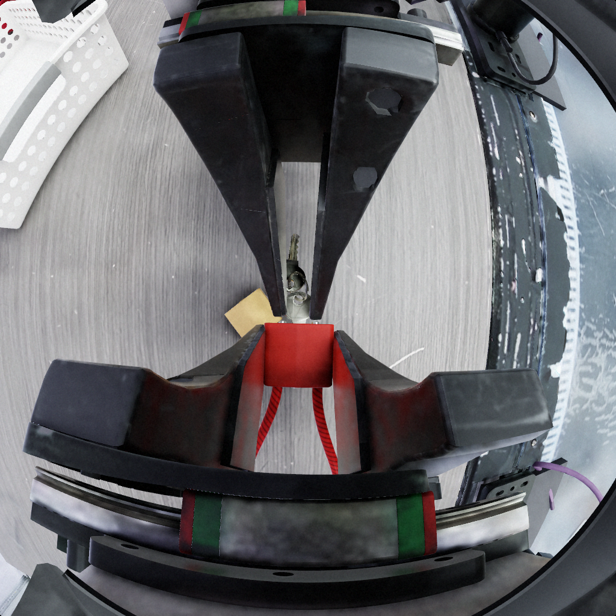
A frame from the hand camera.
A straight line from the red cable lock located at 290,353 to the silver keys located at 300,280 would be 4 centimetres long.
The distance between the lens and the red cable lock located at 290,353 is 14 centimetres.
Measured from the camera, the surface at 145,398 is 4 centimetres away.
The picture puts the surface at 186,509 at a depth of 3 centimetres.
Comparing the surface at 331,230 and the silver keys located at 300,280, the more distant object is the silver keys located at 300,280.
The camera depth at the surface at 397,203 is 21 centimetres.
